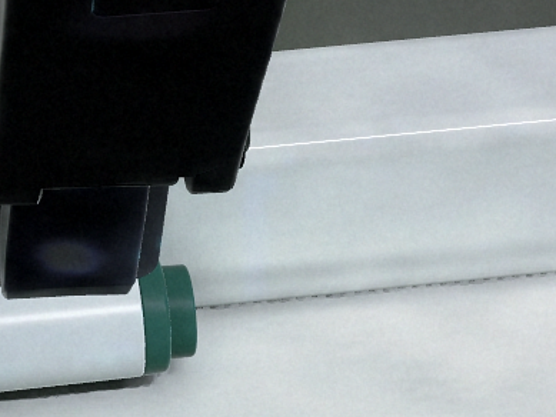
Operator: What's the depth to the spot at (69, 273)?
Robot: 17.3 inches
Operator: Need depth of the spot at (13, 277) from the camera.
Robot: 17.2 inches
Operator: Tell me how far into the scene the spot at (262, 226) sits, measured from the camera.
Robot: 23.1 inches
